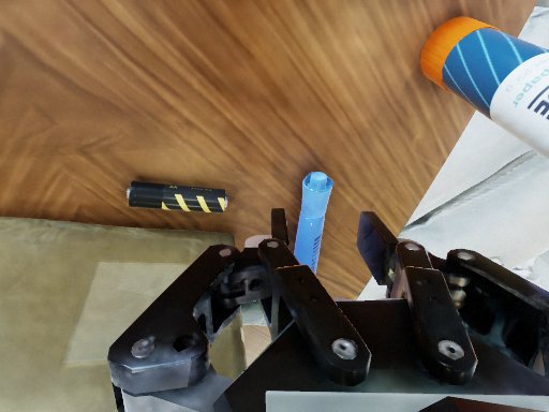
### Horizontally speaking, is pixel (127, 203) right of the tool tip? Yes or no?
No

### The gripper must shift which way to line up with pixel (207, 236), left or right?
Should be left.

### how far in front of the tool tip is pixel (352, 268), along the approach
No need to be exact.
Approx. 2in.

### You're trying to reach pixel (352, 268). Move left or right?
I'm going with right.

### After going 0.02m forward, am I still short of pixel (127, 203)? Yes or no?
No

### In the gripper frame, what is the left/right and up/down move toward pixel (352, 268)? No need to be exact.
It's 2in right and 3in down in the gripper's frame.

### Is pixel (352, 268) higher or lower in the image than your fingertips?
In the image, pixel (352, 268) appears lower than the fingertips.

